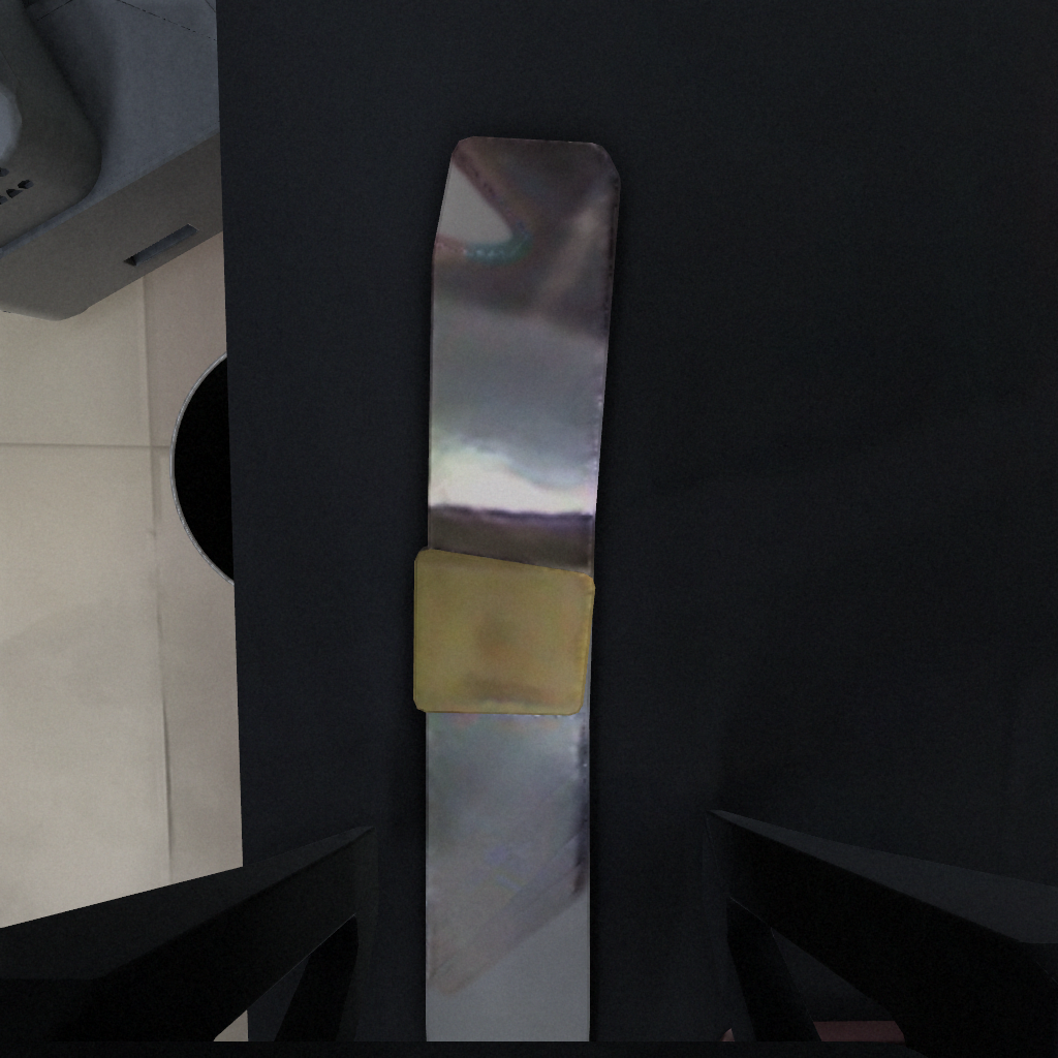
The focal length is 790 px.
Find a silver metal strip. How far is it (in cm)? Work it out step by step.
Position in the image: (543, 196)
Edge pixels: (414, 587), (595, 594)
Size in the image = sqrt((595 - 414)^2 + (594 - 587)^2) = 181 px
Actual size: about 2.7 cm
Depth = focal length * actual size / size in the image = 790 * 2.7 / 181 = 11.8 cm
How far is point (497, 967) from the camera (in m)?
0.129
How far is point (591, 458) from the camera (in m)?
0.118
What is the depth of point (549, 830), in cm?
12.6
